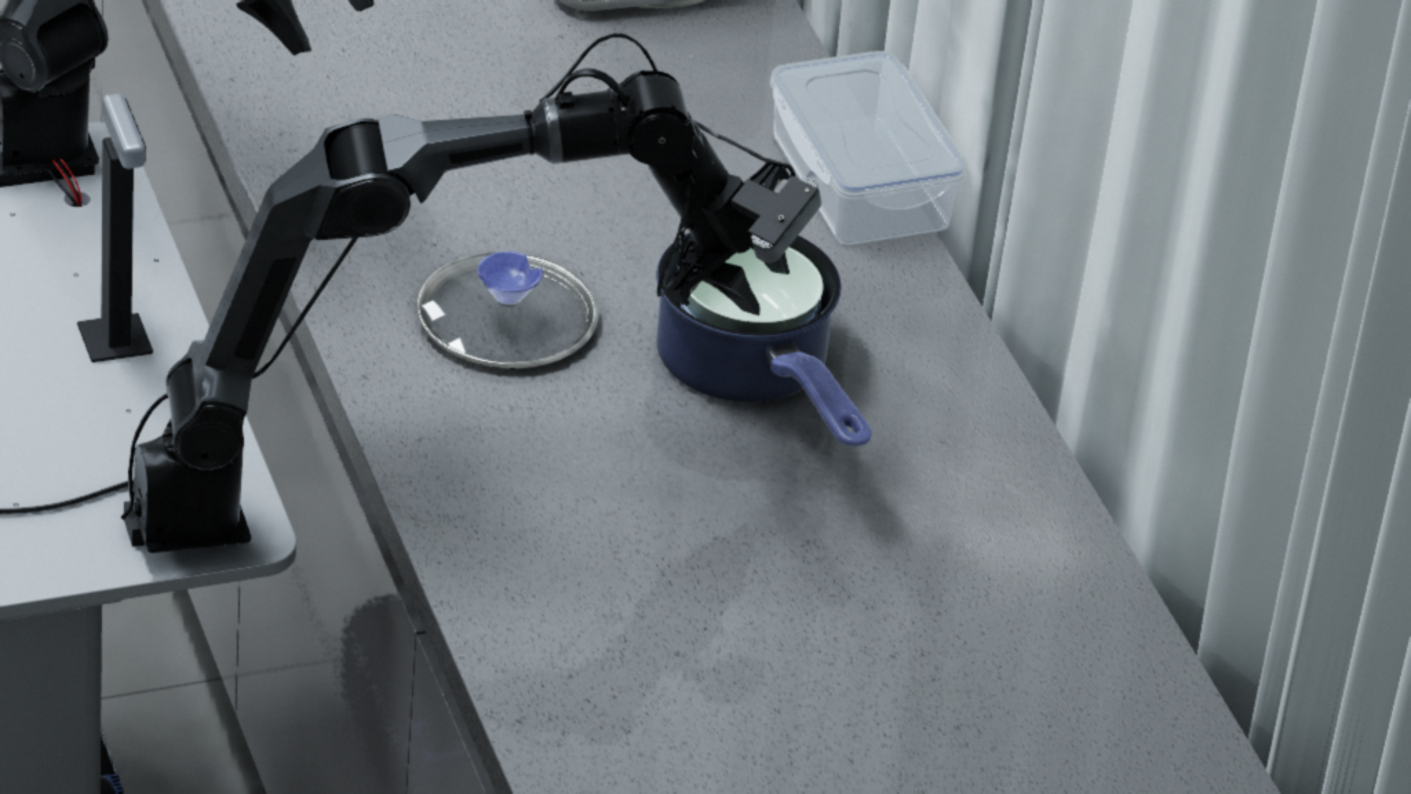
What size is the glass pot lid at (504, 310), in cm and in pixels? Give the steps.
Actual size ≈ 16.8 cm
Edges: (416, 310), (597, 310)
Size in pixels = 597 − 416 = 181 px
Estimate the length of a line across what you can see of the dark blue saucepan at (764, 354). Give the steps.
Actual size ≈ 14.5 cm
Edges: (672, 373), (828, 341)
Size in pixels = √((828 − 672)² + (373 − 341)²) = 159 px
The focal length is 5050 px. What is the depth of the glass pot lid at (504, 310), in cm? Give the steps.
Depth = focal length × actual size / size in pixels = 5050 × 16.8 / 181 = 468.7 cm
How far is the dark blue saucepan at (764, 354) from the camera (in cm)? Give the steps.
Depth = focal length × actual size / size in pixels = 5050 × 14.5 / 159 = 460.5 cm
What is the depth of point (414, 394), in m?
4.574
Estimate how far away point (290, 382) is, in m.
4.839
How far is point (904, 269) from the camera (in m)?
4.778
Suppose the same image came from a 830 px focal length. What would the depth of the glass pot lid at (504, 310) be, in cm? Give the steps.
Depth = focal length × actual size / size in pixels = 830 × 16.8 / 181 = 77.0 cm
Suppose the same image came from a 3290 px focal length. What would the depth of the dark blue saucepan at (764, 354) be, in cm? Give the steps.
Depth = focal length × actual size / size in pixels = 3290 × 14.5 / 159 = 300.0 cm
